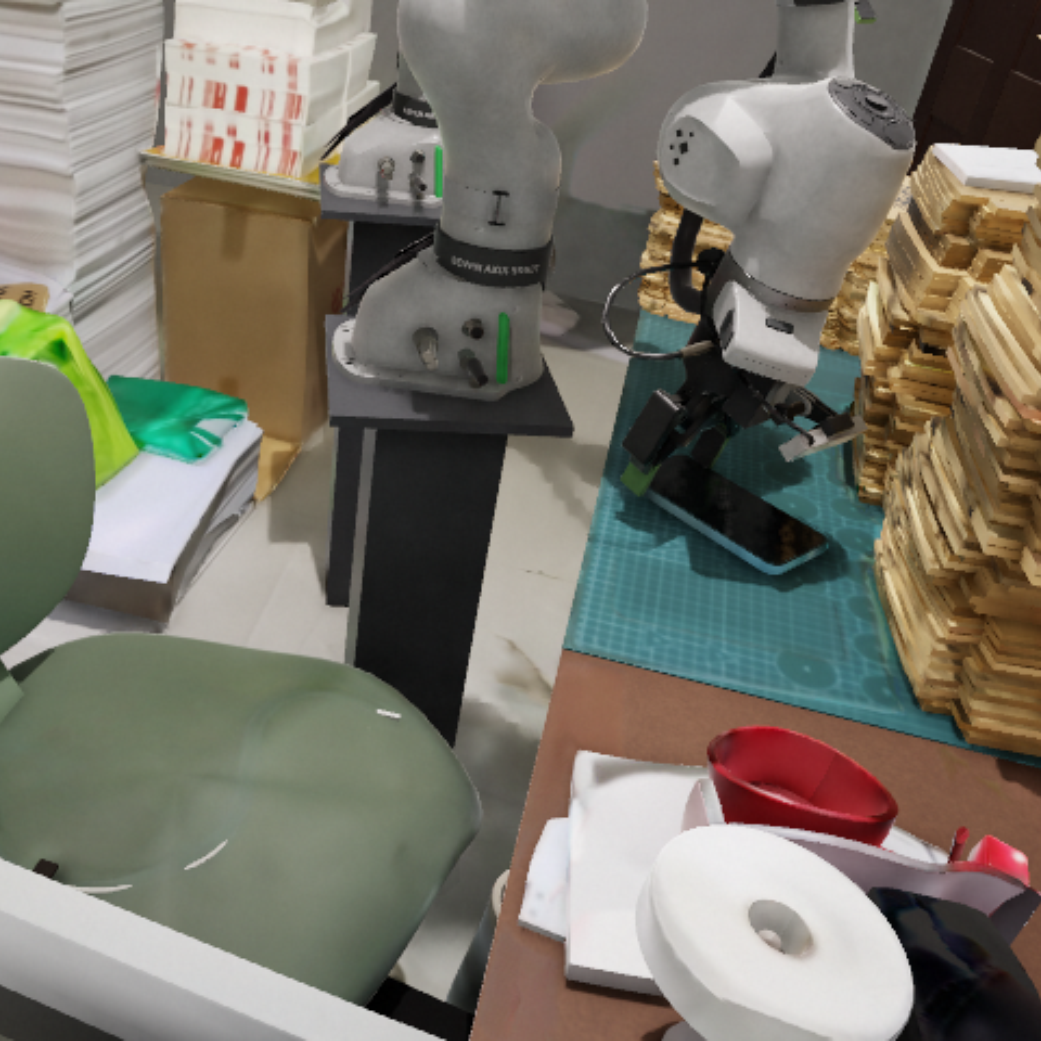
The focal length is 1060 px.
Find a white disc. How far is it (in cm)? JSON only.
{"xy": [714, 977], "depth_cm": 41.2}
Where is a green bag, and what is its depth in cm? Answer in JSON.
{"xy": [202, 428], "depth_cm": 203.6}
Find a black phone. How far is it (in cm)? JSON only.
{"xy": [716, 504], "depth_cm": 91.4}
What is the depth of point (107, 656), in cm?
106.9
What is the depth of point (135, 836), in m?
0.88
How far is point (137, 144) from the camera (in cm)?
214.9
